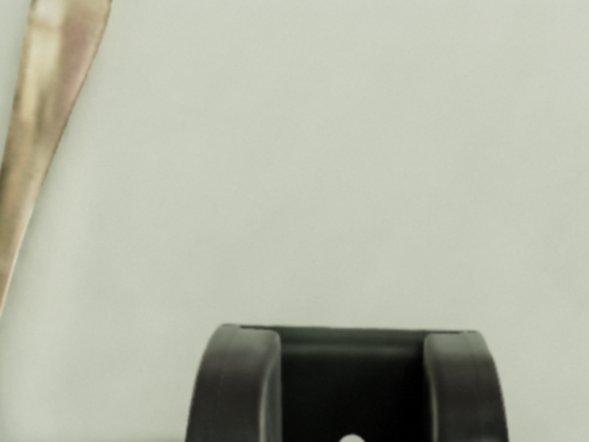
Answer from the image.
Prompt: What's the distance to the point at (238, 83) from the camera position?
1. 125 mm
2. 236 mm
Response: 2

Prompt: So how far is the point at (257, 81) from the point at (58, 292)?
1. 64 mm
2. 98 mm
Response: 1

Prompt: For this image, determine the depth of the point at (257, 81).
1. 114 mm
2. 236 mm
3. 489 mm
Response: 2

Prompt: depth of the point at (499, 250)
1. 1059 mm
2. 498 mm
3. 234 mm
4. 110 mm
Response: 3

Prompt: What depth would a depth sensor at the camera report for the point at (338, 234)?
1. 236 mm
2. 681 mm
3. 1155 mm
4. 401 mm
Response: 1

